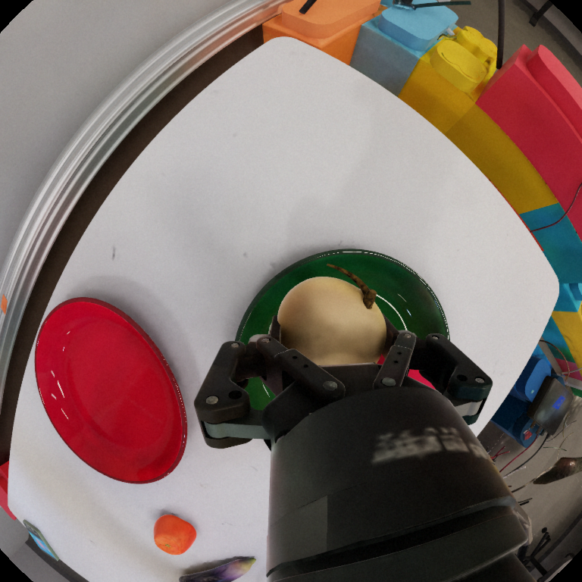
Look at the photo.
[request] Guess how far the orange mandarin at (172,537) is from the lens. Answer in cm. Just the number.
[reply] 23.6
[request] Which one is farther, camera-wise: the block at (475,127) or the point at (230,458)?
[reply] block at (475,127)
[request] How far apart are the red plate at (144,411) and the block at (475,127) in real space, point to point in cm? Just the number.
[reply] 81.0
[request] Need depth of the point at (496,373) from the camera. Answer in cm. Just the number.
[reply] 28.0
